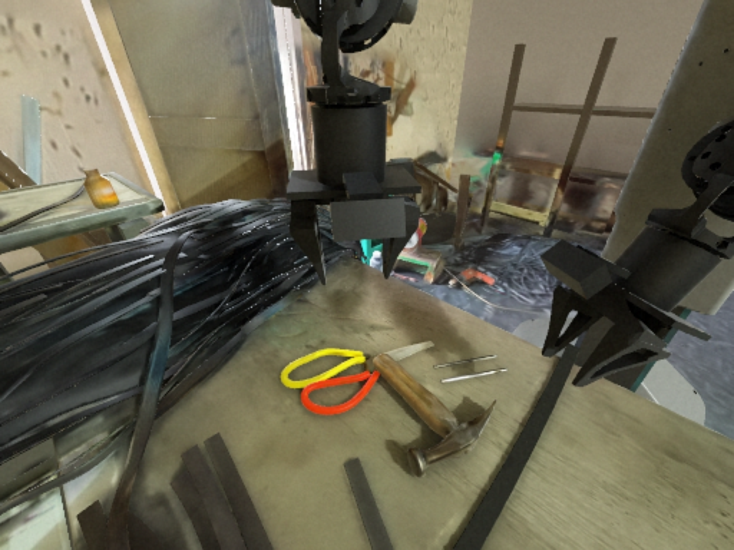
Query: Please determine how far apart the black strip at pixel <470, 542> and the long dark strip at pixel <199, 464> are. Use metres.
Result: 0.267 metres
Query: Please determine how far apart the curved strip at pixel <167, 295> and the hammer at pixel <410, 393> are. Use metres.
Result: 0.360 metres
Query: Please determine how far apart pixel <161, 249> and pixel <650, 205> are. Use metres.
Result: 0.768 metres
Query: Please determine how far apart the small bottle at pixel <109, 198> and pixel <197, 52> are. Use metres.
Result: 0.669 metres
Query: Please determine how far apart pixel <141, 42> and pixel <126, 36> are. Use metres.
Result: 0.058 metres
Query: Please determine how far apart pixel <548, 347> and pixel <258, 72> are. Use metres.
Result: 1.085 metres
